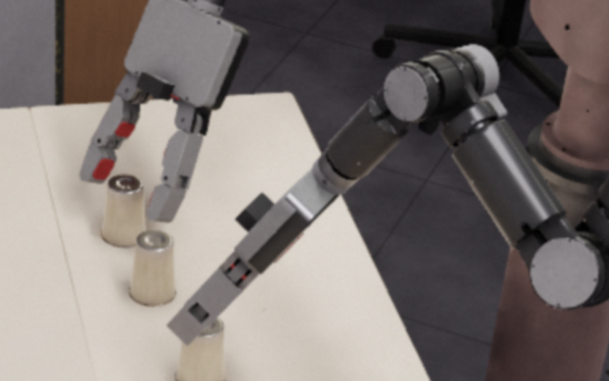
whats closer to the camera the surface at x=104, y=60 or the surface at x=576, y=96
The surface at x=576, y=96 is nearer.

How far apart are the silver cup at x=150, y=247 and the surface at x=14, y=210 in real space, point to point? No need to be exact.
Around 1 ft.

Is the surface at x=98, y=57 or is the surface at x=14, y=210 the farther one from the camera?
That's the surface at x=98, y=57.

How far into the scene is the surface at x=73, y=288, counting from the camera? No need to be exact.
Looks like 7 ft.

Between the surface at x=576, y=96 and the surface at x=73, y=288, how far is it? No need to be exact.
Somewhere around 2 ft.

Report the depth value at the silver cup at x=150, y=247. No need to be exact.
About 7 ft.

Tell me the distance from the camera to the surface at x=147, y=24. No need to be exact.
Approximately 7 ft.

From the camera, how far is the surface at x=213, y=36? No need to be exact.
7 ft or so.

